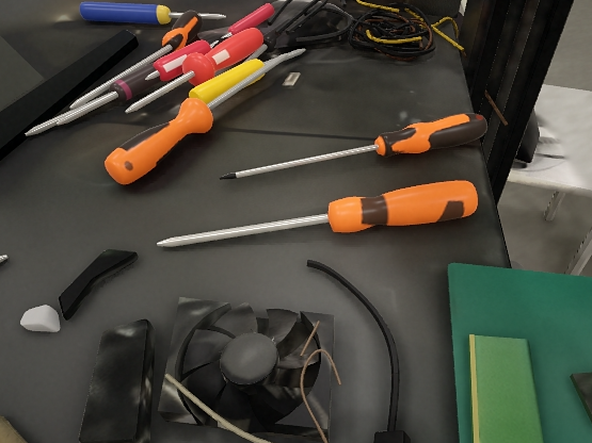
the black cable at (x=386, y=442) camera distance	24.9 cm.
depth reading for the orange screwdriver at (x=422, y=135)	42.3 cm.
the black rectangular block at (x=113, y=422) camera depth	25.9 cm.
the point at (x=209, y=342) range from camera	29.3 cm.
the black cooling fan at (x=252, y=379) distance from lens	26.8 cm.
